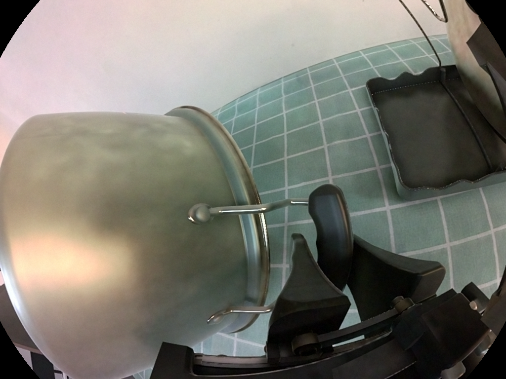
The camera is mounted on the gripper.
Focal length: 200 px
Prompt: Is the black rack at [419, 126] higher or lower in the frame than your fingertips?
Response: higher

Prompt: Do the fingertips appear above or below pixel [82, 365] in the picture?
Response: above

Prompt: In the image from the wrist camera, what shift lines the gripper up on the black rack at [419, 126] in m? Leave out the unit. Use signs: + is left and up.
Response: (-0.119, 0.086)

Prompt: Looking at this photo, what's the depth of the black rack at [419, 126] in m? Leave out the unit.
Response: 0.134

